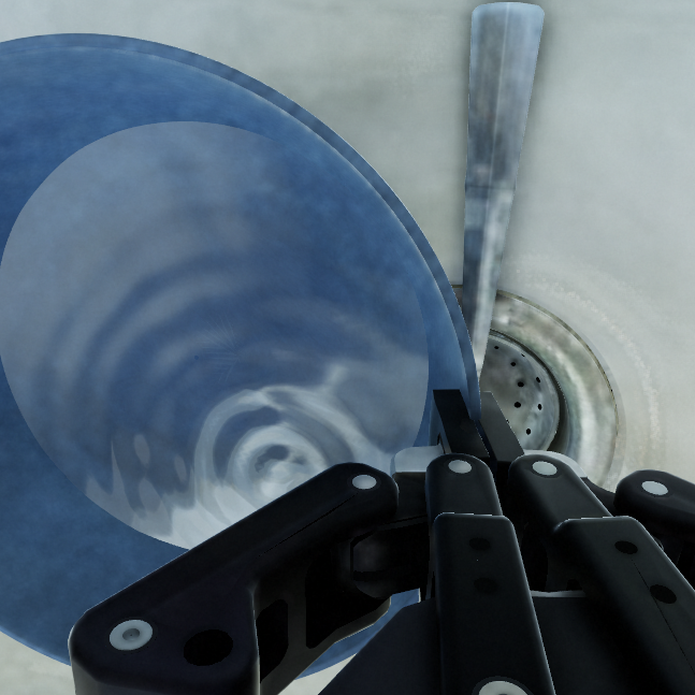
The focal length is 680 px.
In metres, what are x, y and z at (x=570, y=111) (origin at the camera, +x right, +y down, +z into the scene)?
(0.068, -0.072, 0.209)

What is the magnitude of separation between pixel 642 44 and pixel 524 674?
0.189 metres

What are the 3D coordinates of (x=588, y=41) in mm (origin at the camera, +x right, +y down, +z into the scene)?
(71, -90, 202)

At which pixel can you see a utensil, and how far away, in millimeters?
(510,35), 202 millimeters

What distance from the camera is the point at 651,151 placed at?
0.678 ft

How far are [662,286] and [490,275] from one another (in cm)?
5.5

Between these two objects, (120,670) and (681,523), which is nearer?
(120,670)

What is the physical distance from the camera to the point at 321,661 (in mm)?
179

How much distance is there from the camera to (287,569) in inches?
3.88

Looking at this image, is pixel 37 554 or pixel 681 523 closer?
pixel 681 523

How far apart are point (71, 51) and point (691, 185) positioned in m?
0.174

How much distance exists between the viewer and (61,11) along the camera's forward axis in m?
0.231

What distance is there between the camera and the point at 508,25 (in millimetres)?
201

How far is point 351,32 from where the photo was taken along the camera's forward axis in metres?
0.216

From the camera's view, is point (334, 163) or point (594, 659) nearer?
point (594, 659)

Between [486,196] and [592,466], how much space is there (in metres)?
0.108

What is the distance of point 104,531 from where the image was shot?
0.750ft

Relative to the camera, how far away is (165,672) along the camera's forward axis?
3.00 inches
